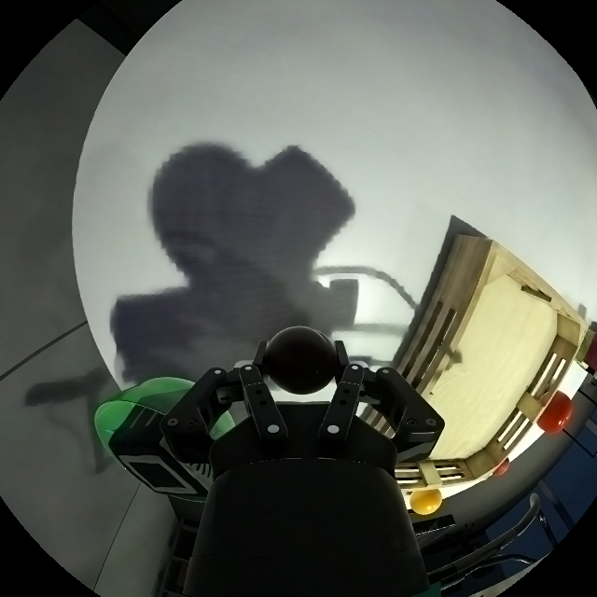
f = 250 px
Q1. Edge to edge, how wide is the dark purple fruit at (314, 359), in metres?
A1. About 0.049 metres.

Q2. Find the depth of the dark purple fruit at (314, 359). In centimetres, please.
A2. About 15.6 centimetres.

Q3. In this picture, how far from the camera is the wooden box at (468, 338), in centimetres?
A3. About 21.9 centimetres.

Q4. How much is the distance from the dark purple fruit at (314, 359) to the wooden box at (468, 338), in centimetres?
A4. About 18.3 centimetres.

